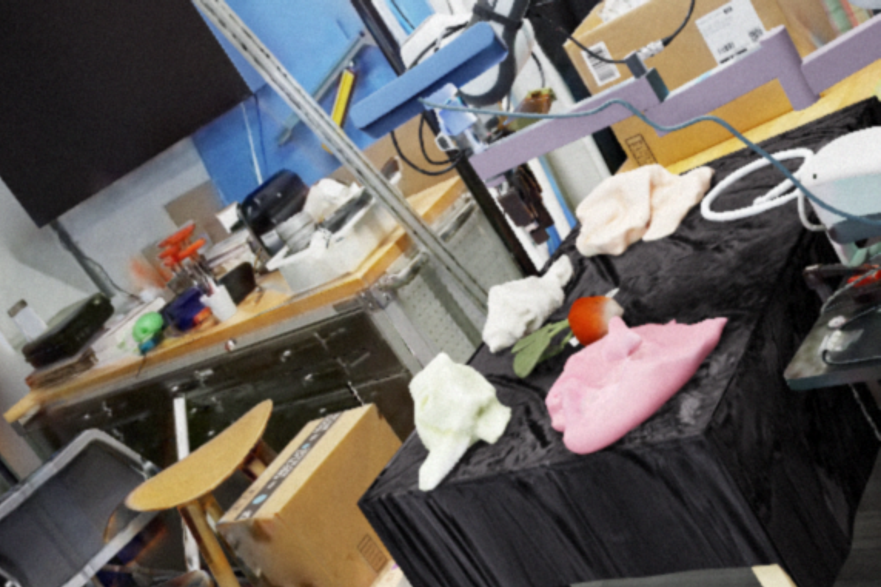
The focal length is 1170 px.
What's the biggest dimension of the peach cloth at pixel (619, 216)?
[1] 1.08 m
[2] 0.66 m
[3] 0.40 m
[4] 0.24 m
[4]
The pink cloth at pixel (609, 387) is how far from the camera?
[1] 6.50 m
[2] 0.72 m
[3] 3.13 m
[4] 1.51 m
[4]
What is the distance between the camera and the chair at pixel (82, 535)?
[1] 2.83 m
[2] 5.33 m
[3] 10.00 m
[1]
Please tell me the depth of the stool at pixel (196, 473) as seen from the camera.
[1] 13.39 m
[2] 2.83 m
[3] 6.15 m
[2]
